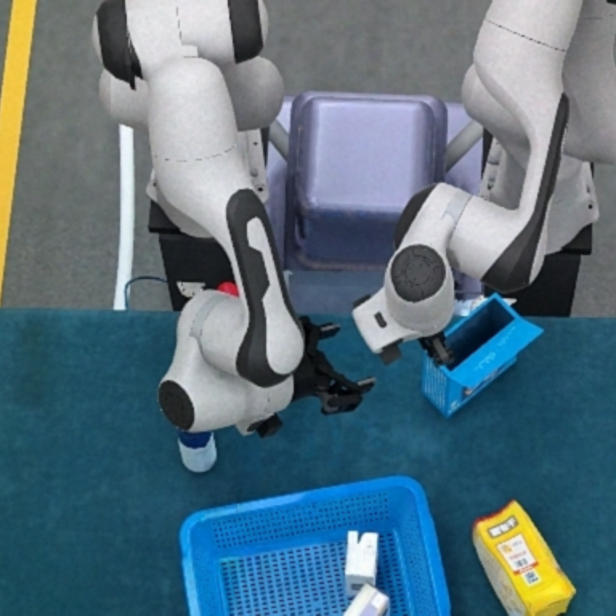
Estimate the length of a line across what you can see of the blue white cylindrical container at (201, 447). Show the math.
Actual size ≈ 4.9 cm
Edge pixels: (181, 451), (214, 445)
Apparent size = √((214 − 181)² + (451 − 445)²) = 34 px
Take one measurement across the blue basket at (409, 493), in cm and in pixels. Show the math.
Actual size ≈ 35.9 cm
Edge pixels: (179, 545), (437, 545)
Apparent size = 437 − 179 = 258 px
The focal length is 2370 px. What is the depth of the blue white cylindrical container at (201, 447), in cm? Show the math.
Depth = focal length × actual size ÷ apparent size = 2370 × 4.9 ÷ 34 = 341.6 cm
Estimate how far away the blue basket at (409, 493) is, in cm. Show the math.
Depth = focal length × actual size ÷ apparent size = 2370 × 35.9 ÷ 258 = 329.8 cm
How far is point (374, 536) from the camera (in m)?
3.29
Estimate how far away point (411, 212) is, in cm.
298.4
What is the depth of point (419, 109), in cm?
365.0
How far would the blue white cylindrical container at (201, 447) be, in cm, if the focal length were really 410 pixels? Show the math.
Depth = focal length × actual size ÷ apparent size = 410 × 4.9 ÷ 34 = 59.1 cm
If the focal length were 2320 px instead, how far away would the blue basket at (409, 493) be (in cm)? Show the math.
Depth = focal length × actual size ÷ apparent size = 2320 × 35.9 ÷ 258 = 322.8 cm
